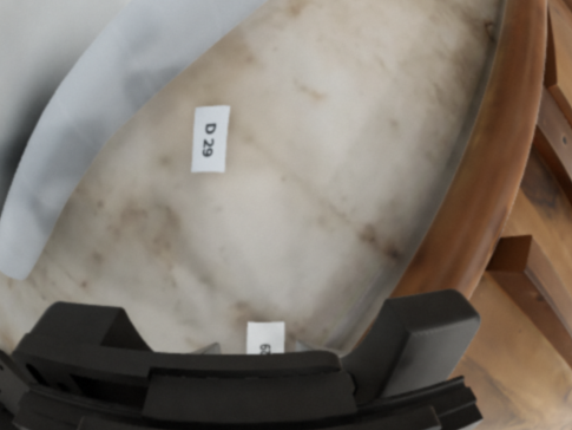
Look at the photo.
the white code label at pixel (x=208, y=144) span across: 0.7 inches
the white code label at pixel (x=208, y=144) observed depth: 5.8 inches
the white rolled sheet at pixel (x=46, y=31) z distance from camera: 3.9 inches
